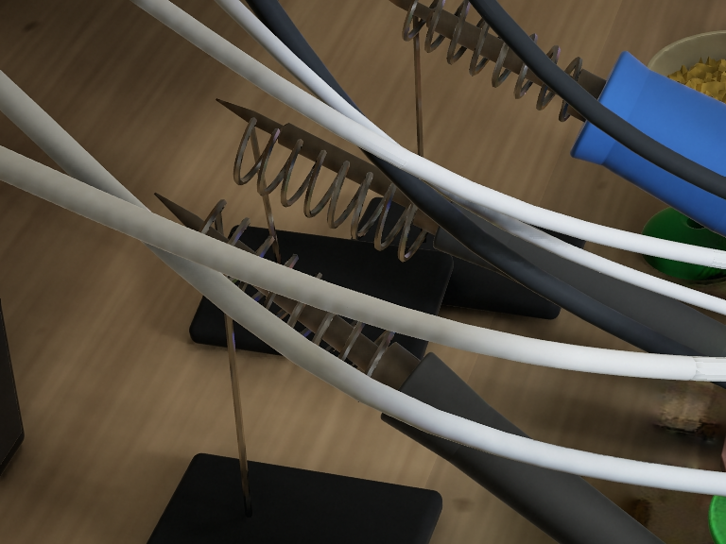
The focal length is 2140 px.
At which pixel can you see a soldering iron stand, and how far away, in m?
(359,264), 0.678 m

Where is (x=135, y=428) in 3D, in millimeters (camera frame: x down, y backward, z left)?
(47, -641, 68)

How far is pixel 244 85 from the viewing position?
803 mm

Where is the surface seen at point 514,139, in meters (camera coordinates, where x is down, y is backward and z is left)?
(-0.047, -0.764, -0.054)

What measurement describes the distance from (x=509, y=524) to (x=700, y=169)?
0.593 feet

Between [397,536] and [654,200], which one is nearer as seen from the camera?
[397,536]

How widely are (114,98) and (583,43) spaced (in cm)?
18.0

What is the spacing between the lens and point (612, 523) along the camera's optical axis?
510 mm

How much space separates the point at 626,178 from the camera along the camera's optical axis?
0.63m

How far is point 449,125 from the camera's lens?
30.45 inches

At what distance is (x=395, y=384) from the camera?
51.6cm

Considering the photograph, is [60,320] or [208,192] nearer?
[60,320]

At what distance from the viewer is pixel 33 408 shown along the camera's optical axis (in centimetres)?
65.1

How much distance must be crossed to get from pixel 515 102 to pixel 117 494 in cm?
24.5

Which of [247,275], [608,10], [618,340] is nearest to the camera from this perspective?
[247,275]

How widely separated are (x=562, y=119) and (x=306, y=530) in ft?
0.48

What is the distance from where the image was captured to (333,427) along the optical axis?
0.64 m

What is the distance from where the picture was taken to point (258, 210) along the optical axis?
73.4cm
